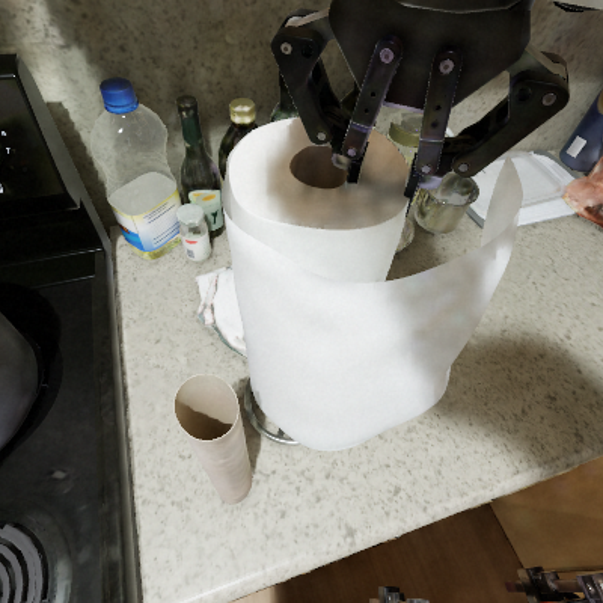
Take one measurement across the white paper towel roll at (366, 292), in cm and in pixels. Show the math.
True size ~ 18.4 cm
Edges: (232, 268), (483, 314)
Size in pixels = sqrt((483 - 232)**2 + (314 - 268)**2) = 255 px
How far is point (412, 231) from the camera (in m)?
0.734
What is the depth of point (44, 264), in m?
0.617
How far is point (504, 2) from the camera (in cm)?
13.6
